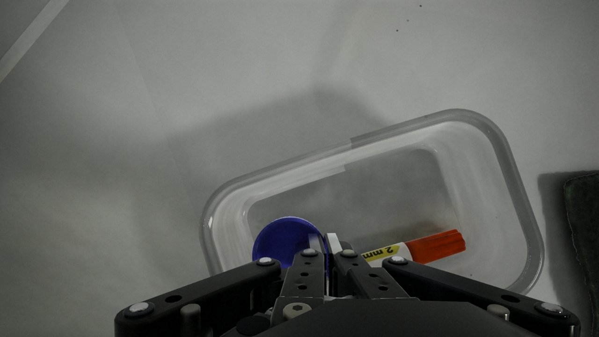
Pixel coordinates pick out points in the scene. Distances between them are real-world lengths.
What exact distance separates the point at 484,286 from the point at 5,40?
0.32 metres

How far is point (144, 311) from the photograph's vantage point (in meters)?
0.08

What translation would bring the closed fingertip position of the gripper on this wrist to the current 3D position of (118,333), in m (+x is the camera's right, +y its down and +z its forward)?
(-0.057, -0.004, -0.094)

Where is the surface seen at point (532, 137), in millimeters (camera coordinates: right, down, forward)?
(167, -22, 226)

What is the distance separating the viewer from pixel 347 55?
9.02 inches

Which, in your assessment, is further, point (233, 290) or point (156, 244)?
point (156, 244)

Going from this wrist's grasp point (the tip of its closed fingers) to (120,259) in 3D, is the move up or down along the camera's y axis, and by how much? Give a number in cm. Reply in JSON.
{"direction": "down", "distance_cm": 2.0}

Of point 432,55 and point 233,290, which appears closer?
point 233,290

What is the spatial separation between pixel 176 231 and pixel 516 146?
0.25m

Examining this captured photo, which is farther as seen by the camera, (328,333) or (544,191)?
(544,191)

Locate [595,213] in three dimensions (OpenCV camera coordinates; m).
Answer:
(0.199, 0.030, 0.211)

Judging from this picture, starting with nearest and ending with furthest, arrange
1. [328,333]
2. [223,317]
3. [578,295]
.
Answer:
[328,333] → [223,317] → [578,295]

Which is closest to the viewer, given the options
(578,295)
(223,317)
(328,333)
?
(328,333)

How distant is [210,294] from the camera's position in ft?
0.31

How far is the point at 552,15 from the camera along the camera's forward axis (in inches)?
9.05

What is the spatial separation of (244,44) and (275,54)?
0.02 metres

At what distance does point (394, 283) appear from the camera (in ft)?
0.30

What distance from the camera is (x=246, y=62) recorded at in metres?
0.23

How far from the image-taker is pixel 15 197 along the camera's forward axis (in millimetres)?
226

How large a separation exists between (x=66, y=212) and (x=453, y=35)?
0.31m

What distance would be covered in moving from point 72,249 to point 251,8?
0.22 m

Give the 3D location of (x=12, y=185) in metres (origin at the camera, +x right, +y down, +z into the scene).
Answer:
(-0.206, 0.012, 0.226)

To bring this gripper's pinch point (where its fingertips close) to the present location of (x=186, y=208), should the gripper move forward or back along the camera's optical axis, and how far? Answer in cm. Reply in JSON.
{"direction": "forward", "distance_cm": 5.2}

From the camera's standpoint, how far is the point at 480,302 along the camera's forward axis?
9.2 centimetres

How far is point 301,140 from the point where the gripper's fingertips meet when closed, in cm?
8.5

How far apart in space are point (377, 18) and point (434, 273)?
0.623 ft

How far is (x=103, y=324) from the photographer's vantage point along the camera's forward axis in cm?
22.1
